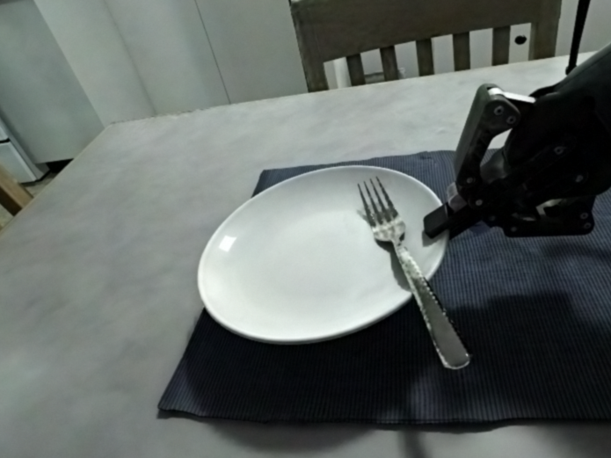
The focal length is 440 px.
Prompt: How do the chair at column 325, row 11 and the fork at column 433, row 312 compare, which is closer to the camera?
Response: fork

Prompt: Which lies at a shorter distance from the camera: the spot at column 364, row 140 or the spot at column 269, row 213?
Response: spot at column 269, row 213

Prompt: Camera distance of the spot at column 54, row 304? Give it in millimeters. Leave out the unit.
Response: 447

Prompt: Tell me the distance from the camera to the spot at column 323, row 116. Give it in millimeters. Leave out the unit.
Response: 663

Prompt: Compute the norm of the vector from the chair at column 325, row 11 to the fork at column 433, row 312. Give it in millimeters. Leave out the unit.
Response: 625

Prompt: Does the spot at column 520, row 433 or the spot at column 463, row 50 sit farther from the camera?
Response: spot at column 463, row 50

Prompt: Can you estimate how far the spot at column 547, row 388 is from the spot at column 364, row 140? Give it in millimeters. Leave out the unit.
Response: 390

